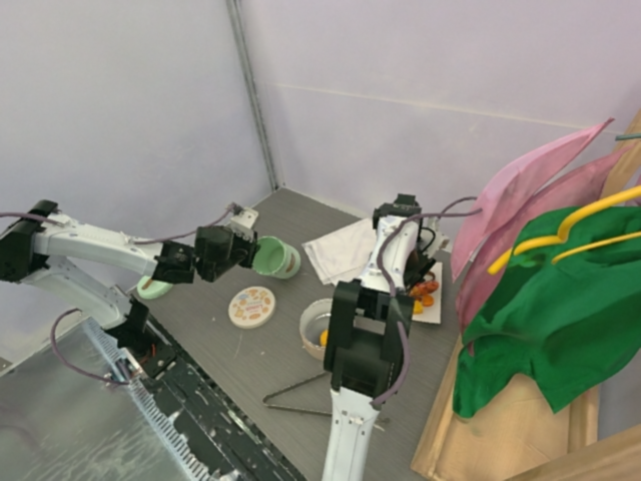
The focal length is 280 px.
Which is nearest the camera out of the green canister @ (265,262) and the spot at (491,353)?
spot at (491,353)

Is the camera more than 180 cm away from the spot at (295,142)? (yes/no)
no

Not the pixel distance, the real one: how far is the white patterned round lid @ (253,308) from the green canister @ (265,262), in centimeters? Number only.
14.8

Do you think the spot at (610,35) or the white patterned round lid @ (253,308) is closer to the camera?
spot at (610,35)

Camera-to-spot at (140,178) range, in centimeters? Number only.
88.4

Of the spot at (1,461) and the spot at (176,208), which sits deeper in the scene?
spot at (176,208)

